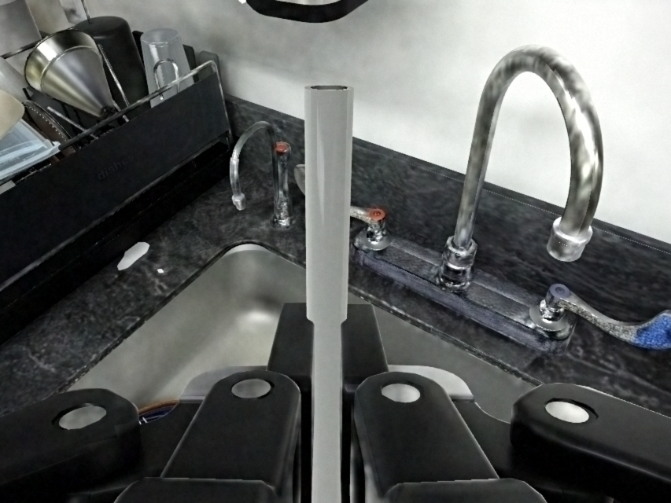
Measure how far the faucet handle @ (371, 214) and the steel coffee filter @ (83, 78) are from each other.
34.7 centimeters
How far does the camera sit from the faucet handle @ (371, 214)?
55.6 centimeters
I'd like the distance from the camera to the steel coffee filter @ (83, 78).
53.0 centimeters
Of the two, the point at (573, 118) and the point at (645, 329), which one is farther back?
The point at (645, 329)
